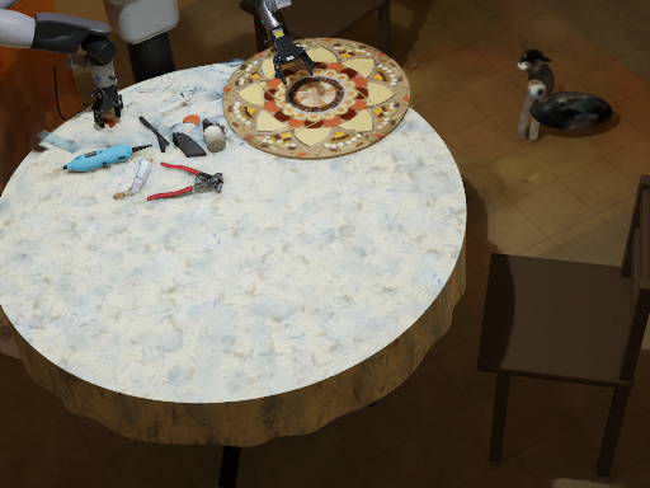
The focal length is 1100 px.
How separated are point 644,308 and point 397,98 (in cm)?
90.7

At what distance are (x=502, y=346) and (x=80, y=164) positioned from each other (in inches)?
47.04

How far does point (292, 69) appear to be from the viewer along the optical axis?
3.140m

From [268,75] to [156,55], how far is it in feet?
1.092

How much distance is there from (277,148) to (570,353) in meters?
0.931

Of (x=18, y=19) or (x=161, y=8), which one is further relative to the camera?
(x=161, y=8)

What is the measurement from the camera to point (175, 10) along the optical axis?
3094 millimetres

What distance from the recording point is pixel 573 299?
115.67 inches

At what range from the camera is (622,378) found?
2.740 meters

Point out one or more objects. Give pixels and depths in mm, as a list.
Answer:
- chair [561, 301]: 2934 mm
- red handled tile nippers [213, 183]: 2812 mm

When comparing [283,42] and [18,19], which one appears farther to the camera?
[283,42]

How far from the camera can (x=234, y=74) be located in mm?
3138

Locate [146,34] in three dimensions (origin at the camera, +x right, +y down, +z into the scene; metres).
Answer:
(-0.500, -0.585, 3.079)

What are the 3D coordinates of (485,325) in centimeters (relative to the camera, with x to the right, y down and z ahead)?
(42.3, 21.6, 289.2)

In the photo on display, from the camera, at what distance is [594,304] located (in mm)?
2922

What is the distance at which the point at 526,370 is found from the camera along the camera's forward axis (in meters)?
2.788

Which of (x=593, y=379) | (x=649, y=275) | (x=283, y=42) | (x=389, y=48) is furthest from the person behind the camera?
(x=389, y=48)

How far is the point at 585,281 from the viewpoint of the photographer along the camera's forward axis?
117.26 inches
